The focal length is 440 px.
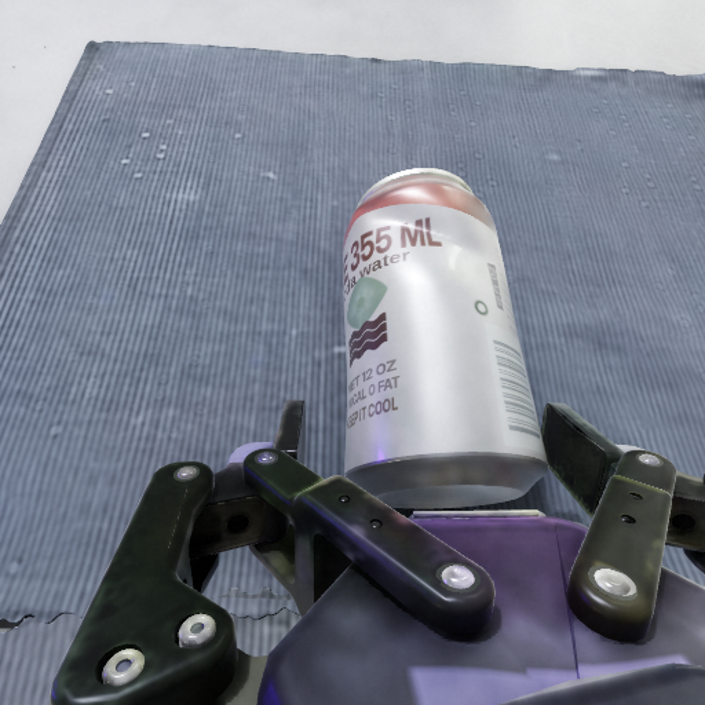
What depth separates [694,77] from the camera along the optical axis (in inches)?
12.30

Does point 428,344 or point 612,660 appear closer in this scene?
point 612,660

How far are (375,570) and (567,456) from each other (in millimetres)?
93

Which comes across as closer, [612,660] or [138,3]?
[612,660]

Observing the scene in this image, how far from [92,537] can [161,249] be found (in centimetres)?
13.3

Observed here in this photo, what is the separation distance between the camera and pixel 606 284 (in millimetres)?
230

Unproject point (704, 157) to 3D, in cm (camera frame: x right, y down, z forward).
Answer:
(22.5, -12.4, 28.1)

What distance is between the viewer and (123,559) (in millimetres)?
78

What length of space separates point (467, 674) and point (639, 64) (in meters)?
0.423

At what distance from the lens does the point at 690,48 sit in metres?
0.344

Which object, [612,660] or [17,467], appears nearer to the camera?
[612,660]

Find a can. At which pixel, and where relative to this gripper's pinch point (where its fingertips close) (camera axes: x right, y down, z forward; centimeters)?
[482,445], offset (0.9, 0.2, -5.4)

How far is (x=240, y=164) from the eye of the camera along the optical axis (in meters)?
0.251

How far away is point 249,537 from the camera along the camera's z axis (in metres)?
0.110

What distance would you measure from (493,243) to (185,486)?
12.8cm

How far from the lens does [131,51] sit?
29.1 centimetres

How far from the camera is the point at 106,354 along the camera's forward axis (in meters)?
0.193

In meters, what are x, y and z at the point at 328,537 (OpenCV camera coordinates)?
(-0.005, 0.036, 0.085)
